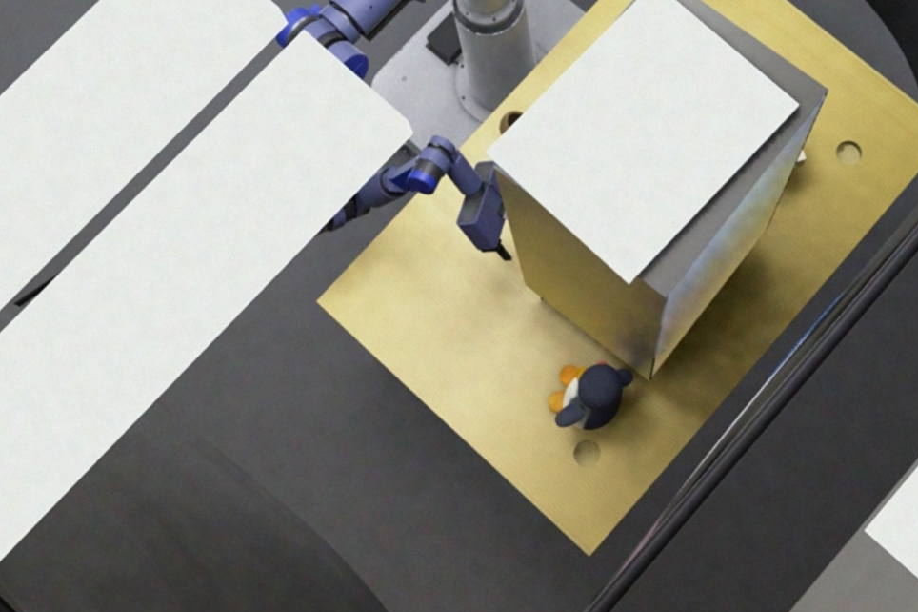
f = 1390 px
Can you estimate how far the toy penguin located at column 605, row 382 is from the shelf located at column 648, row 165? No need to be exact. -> 0.8 m
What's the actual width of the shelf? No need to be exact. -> 0.4 m
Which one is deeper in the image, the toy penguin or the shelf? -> the toy penguin
